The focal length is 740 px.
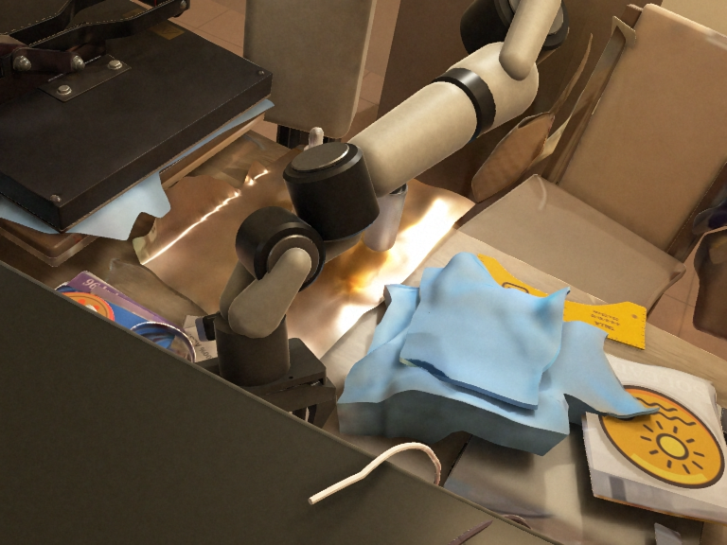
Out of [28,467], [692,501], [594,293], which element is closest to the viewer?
[28,467]

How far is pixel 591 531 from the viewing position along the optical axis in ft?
2.26

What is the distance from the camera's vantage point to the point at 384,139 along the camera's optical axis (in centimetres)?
58.2

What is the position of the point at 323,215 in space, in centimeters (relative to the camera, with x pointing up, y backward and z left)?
(4.3, -55.4, 3.0)

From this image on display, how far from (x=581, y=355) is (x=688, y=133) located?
0.85 m

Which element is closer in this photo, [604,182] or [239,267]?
[239,267]

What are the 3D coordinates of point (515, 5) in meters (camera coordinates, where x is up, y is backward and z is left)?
(0.244, -0.677, -0.139)

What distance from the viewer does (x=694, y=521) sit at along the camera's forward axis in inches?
28.25

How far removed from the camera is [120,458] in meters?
0.36

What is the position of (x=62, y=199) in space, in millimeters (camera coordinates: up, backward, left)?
(75, -755, 306)

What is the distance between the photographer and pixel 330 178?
0.54 m

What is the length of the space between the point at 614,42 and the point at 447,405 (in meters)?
1.06

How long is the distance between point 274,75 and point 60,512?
81.4 cm

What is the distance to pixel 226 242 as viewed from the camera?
922 millimetres

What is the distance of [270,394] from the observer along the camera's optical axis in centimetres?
57.7

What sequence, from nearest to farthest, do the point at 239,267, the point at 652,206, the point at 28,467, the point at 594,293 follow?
1. the point at 28,467
2. the point at 239,267
3. the point at 594,293
4. the point at 652,206

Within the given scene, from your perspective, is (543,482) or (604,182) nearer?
(543,482)

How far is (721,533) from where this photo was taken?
749 millimetres

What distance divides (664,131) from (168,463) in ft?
4.45

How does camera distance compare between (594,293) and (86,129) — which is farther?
(594,293)

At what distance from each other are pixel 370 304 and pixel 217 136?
0.961ft

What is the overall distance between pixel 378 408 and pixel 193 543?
39.3cm

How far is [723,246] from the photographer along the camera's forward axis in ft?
4.80
